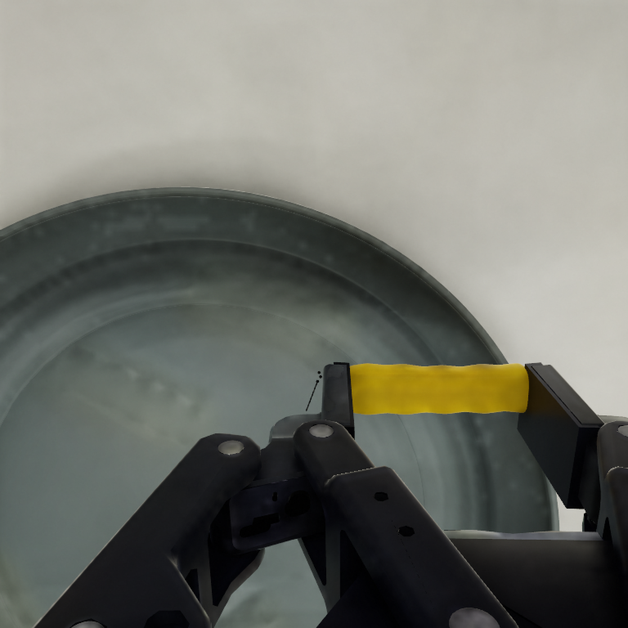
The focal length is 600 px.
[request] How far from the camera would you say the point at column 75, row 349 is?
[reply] Seen from the camera, the point at column 75, row 349 lies at a depth of 0.222 meters.
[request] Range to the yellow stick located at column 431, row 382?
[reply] From the lens, the yellow stick located at column 431, row 382 is about 0.164 meters away.
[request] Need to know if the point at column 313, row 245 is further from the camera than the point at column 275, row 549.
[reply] No.
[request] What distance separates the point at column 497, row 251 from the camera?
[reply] The photo places the point at column 497, row 251 at a depth of 0.228 meters.
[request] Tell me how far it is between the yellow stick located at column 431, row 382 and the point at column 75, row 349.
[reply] Measured point to point, the yellow stick located at column 431, row 382 and the point at column 75, row 349 are 0.134 meters apart.
